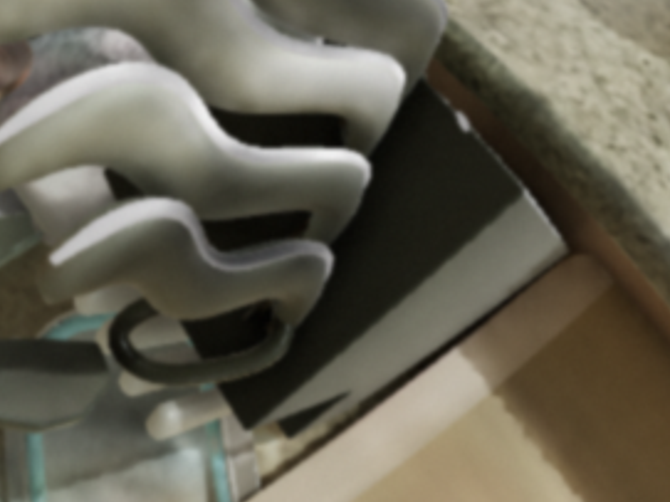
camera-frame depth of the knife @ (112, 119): 7.5 centimeters.
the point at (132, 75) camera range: 7.4 centimeters.
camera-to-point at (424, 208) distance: 15.4 centimeters.
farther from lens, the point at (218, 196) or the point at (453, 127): The point at (453, 127).
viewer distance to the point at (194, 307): 11.4 centimeters.
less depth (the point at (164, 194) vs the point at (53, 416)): The point at (164, 194).
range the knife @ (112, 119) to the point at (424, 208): 9.9 centimeters.
